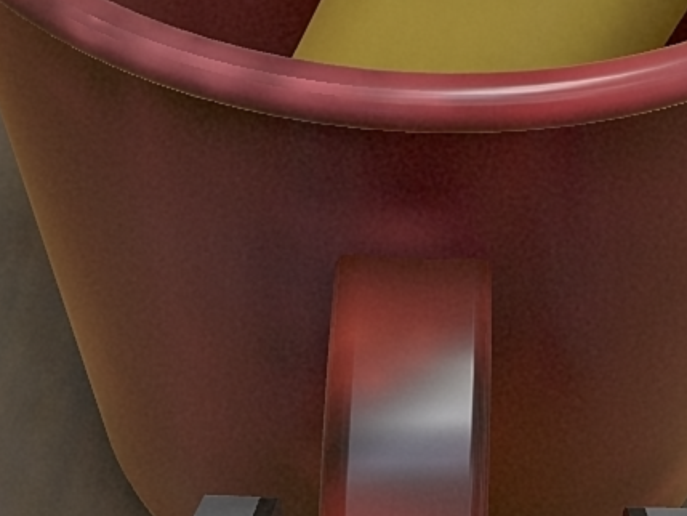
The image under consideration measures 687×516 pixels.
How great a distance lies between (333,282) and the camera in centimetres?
13.1

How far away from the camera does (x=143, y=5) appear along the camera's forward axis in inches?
7.72

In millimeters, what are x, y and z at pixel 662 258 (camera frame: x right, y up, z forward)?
(26, 0, 137)

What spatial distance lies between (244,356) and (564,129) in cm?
4.0

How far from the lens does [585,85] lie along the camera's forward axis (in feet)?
0.376

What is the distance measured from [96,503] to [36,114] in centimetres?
7.0

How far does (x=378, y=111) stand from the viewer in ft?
0.376

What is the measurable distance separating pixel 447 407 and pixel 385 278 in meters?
0.012

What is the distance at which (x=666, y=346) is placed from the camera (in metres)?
0.150

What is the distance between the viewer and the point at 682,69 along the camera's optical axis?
116 mm

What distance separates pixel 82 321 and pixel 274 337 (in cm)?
3.2

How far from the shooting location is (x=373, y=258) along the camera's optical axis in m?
0.131

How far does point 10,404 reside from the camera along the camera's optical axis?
0.207m

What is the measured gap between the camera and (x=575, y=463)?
0.525ft

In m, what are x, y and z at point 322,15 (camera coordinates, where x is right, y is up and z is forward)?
(-0.002, 0.024, 0.171)

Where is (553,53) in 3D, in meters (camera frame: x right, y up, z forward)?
(0.019, 0.019, 0.156)
